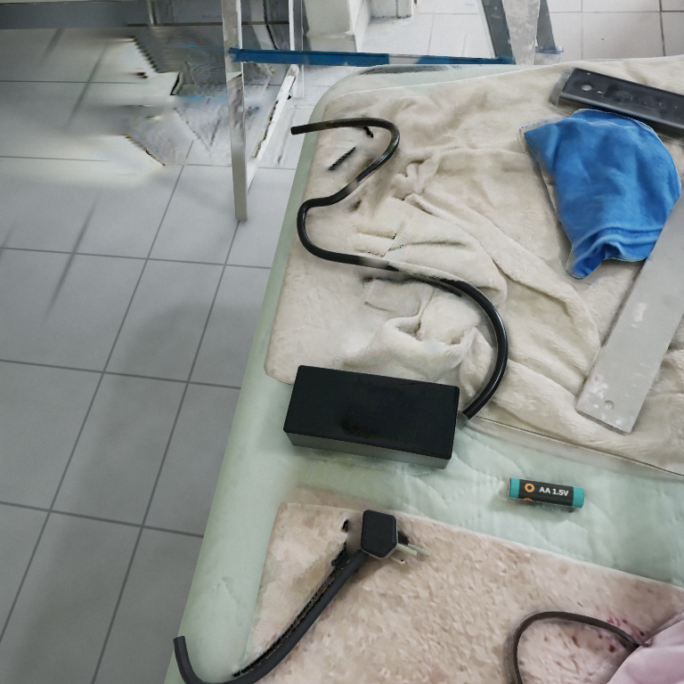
1. the blue cloth located at x=603, y=177 or the steel try square located at x=624, y=394 nearer to camera
The steel try square.
2. Guess how far the black charger block located at x=420, y=421 is from the lens. (in millimetres) Say it as you would aloud.
Four hundred thirty-nine millimetres.
3. what is distance of the point at x=234, y=626 to the camera
(in millimetres) Say it as you would aloud.
Four hundred twenty-two millimetres.
4. Distance, the point at x=203, y=651 to the dark cord located at x=557, y=614, in millimetres? Say it as you would aloud.
Two hundred thirty-three millimetres.
5. What's the range from the camera to the dark cord located at x=557, y=614, in millimetres? Say it as you would aloud.
Three hundred ninety-two millimetres.
6. how far apart the black charger block located at x=420, y=421 and the point at x=234, y=626
(in millimetres) Say it as you would aloud.
One hundred eighty-eight millimetres.
7. Depth to the point at x=547, y=309, please. (in millimetres) Say it as you would aloud.
Four hundred ninety-six millimetres.
8. From this vantage point, how far off is the point at x=417, y=166, in millimetres? Say it as you would aloud.
Five hundred sixty-nine millimetres.
